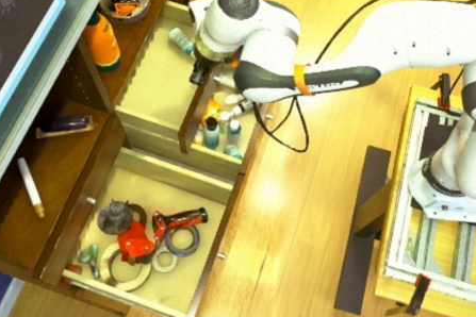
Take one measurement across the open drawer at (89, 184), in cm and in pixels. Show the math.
Physical size ≈ 34.3 cm
Edge pixels: (44, 281), (120, 121)
Size in pixels = sqrt((120 - 44)^2 + (281 - 121)^2) = 177 px
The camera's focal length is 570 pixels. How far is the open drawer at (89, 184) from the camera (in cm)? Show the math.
Depth = focal length * physical size / size in pixels = 570 * 34.3 / 177 = 110.5 cm
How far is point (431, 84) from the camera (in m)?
2.494
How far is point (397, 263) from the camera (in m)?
1.431
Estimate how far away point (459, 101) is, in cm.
166.0
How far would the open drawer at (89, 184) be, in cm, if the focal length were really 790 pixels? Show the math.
Depth = focal length * physical size / size in pixels = 790 * 34.3 / 177 = 153.1 cm
